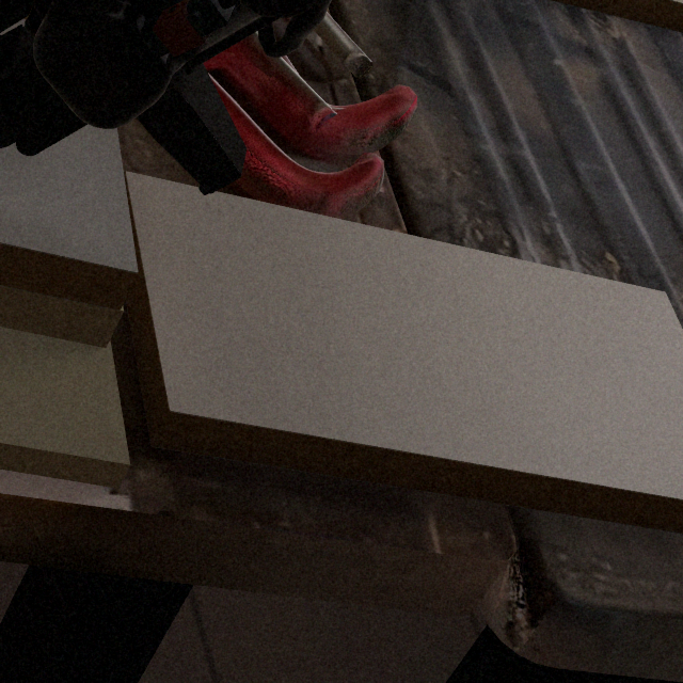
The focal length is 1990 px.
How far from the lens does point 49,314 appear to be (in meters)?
0.634

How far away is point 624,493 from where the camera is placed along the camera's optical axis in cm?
70.3

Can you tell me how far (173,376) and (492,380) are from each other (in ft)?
0.431

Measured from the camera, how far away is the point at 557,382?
73.3 centimetres

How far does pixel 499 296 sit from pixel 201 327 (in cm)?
14.2

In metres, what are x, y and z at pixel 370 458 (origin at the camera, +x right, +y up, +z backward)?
(0.010, -0.039, -0.664)

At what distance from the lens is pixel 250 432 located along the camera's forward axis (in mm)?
644

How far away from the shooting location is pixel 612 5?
1.026m

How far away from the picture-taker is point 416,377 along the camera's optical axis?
699 mm

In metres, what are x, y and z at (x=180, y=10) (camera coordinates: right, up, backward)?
(-0.040, 0.082, -0.489)

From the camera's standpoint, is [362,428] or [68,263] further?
[362,428]

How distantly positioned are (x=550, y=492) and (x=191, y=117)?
20.0cm

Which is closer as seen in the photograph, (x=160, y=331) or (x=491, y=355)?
(x=160, y=331)

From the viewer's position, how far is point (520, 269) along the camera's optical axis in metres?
0.779

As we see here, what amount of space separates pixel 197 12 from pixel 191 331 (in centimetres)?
19.3

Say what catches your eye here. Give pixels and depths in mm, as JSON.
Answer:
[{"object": "white board", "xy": [415, 385], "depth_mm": 695}, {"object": "red clamp", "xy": [384, 124], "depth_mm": 811}]

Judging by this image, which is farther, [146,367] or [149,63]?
[146,367]

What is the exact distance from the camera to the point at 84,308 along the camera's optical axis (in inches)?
24.99
